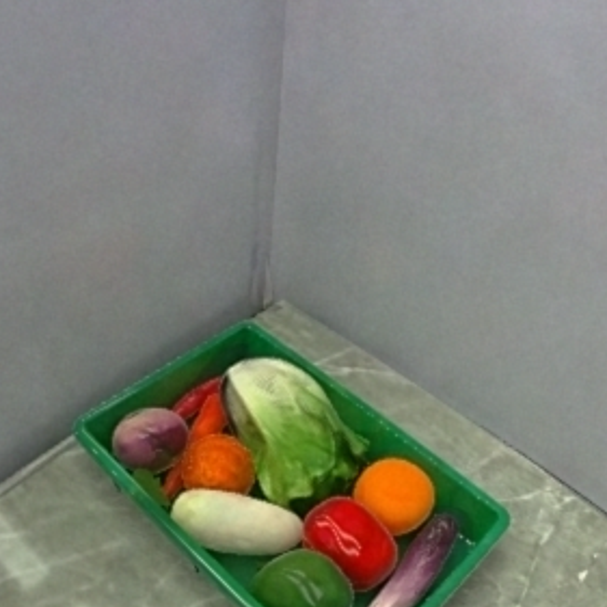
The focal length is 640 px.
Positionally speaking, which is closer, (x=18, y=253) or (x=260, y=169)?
(x=18, y=253)

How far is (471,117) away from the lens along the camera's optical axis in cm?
58.5

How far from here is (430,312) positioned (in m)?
0.728

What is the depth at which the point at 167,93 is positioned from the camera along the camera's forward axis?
59.3 centimetres

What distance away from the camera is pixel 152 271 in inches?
27.29

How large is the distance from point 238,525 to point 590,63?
0.506 m

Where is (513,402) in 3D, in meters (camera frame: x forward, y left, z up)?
(0.698, -0.239, -0.105)

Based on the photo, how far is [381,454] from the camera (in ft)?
2.161

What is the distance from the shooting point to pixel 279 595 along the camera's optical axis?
1.592ft

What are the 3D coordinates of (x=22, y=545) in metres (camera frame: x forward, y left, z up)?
(0.549, 0.273, -0.231)

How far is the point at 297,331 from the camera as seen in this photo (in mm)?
833

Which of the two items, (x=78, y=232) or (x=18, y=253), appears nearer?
(x=18, y=253)

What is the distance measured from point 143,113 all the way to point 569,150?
38.7 centimetres

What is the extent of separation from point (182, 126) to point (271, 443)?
13.00 inches

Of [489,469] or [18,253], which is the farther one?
[489,469]

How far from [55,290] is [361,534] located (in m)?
0.369

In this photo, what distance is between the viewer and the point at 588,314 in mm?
588
